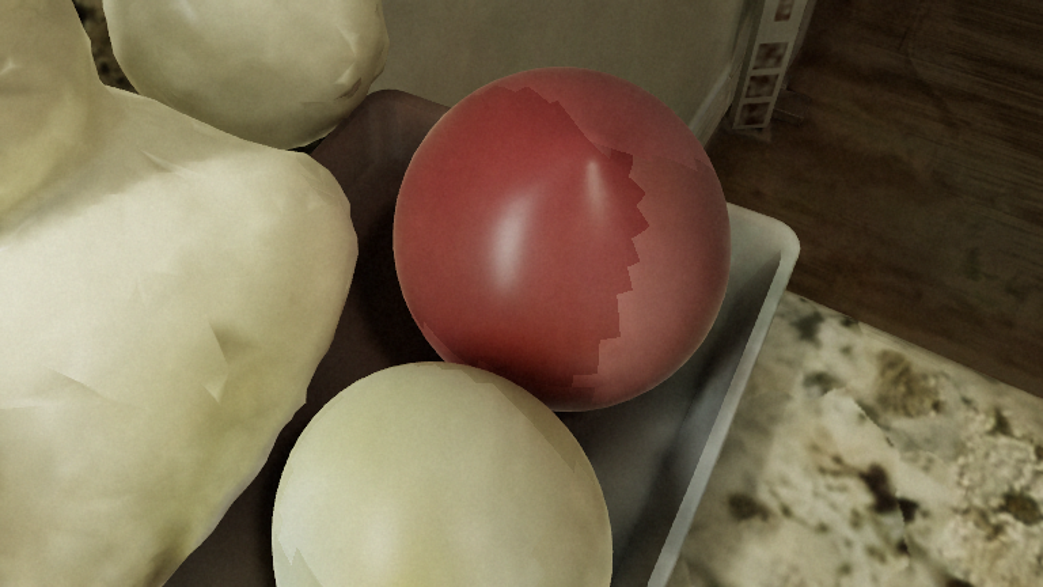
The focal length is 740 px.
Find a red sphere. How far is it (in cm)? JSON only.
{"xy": [526, 245], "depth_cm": 17.0}
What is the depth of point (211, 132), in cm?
20.6
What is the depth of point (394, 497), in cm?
14.0
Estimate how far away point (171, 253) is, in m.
0.168
